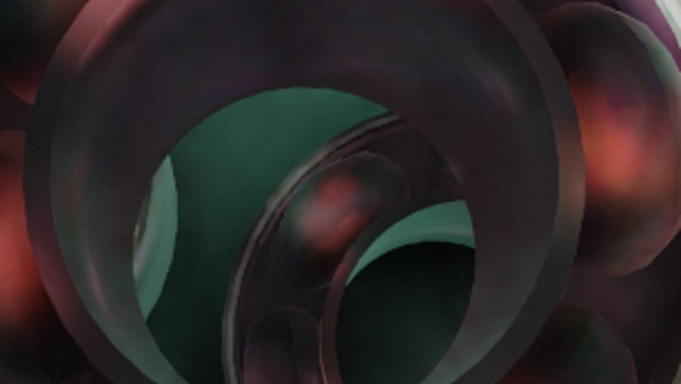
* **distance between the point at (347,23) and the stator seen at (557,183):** 2.3 cm
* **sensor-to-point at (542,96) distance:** 7.3 cm
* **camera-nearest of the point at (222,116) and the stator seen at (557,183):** the stator seen at (557,183)
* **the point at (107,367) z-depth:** 7.0 cm
